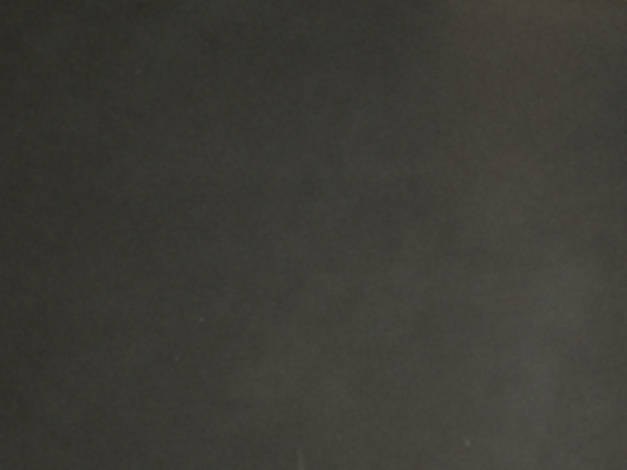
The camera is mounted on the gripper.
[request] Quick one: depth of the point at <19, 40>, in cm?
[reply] 52.6 centimeters from the camera.
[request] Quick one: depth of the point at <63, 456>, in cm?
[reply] 38.7 centimeters from the camera.
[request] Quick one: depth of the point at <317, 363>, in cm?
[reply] 40.9 centimeters from the camera.
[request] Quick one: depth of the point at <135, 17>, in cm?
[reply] 53.6 centimeters from the camera.
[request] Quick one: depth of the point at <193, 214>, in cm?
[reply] 45.6 centimeters from the camera.
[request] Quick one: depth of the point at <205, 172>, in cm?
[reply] 47.0 centimeters from the camera.
